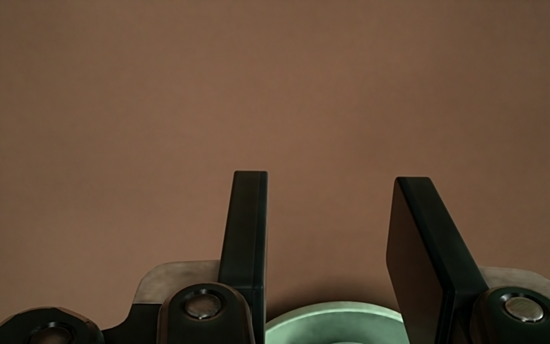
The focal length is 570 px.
Input: What is the depth value of the spot at [438, 177], in cm?
Output: 38.1 centimetres
Input: Estimate the distance from the camera to the spot at [78, 238]. (in cm)
Output: 39.0 centimetres
Input: Which is the more distant of the spot at [361, 98] and the spot at [317, 303]?
Output: the spot at [317, 303]
Input: Tell which is farther away: the spot at [388, 28] or the spot at [524, 305].
Output: the spot at [388, 28]
Input: From the camera's point of view, is the spot at [491, 122] more than 80 centimetres away? True or false?
Output: false
Input: Can you measure the spot at [78, 238] to the spot at [388, 28], in cm?
Output: 24.4 centimetres
